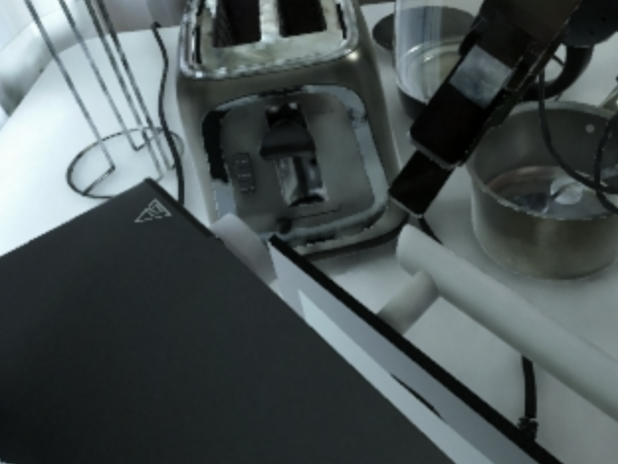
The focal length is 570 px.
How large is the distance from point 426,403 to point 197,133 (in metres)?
0.28

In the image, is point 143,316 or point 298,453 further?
point 143,316

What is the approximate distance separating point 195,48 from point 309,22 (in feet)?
0.54

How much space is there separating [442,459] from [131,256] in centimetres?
14.5

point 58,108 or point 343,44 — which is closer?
point 343,44

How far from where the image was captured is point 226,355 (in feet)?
0.65

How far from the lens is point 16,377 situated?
0.684ft

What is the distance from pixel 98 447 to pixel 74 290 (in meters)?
0.07

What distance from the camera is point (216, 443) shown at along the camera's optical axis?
17.6 cm

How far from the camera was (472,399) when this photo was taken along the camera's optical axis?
0.18 meters

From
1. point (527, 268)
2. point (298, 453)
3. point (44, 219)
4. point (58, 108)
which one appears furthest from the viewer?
point (58, 108)

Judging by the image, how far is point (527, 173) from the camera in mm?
523

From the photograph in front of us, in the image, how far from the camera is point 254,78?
390mm

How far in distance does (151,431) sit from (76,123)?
635mm

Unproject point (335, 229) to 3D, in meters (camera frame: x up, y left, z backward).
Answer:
(0.003, -0.024, -0.473)

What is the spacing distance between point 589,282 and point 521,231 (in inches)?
3.11

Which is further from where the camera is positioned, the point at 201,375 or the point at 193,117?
the point at 193,117

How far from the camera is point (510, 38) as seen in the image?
0.614ft

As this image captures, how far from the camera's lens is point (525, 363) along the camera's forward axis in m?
0.37

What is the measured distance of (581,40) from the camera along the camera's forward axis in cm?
26.8

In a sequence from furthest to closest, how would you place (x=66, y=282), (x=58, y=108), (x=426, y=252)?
(x=58, y=108) > (x=66, y=282) > (x=426, y=252)

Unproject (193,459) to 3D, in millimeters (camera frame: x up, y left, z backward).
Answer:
(-64, 32, -174)

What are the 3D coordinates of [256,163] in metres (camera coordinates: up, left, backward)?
(0.050, 0.036, -0.430)
